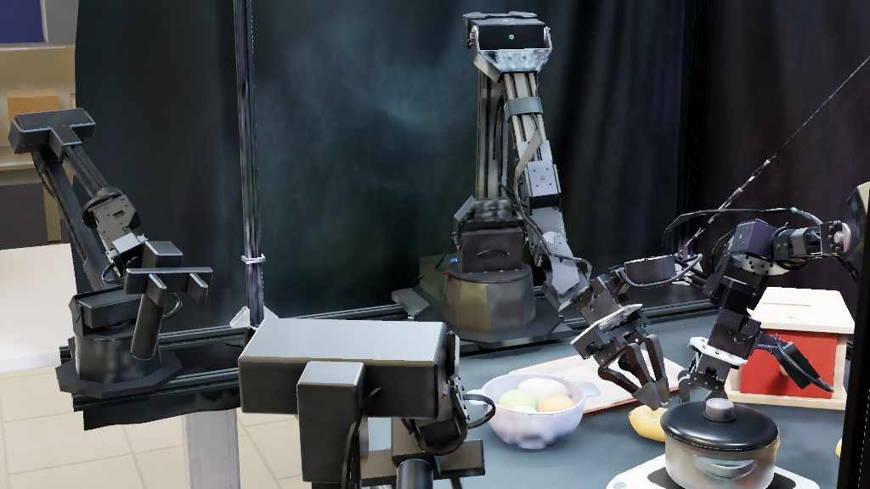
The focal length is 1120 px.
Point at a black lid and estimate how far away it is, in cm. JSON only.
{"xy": [742, 421], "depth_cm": 111.0}
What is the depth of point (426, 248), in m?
1.789
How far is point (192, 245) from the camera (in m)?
1.625
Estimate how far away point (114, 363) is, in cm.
139.6
